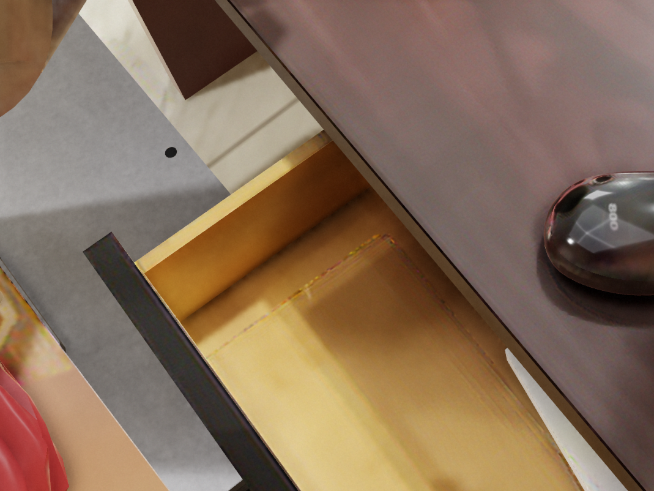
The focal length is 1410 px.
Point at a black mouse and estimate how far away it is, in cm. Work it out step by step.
Position in the image: (631, 245)
Edge pixels: (647, 170), (647, 294)
Apparent size = 294 - 170 = 124 px
Actual size ≈ 5.8 cm
Depth = focal length · actual size / apparent size = 1410 · 5.8 / 124 = 66.0 cm
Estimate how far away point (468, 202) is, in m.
0.677
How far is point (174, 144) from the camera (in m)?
1.113
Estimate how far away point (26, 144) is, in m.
1.134
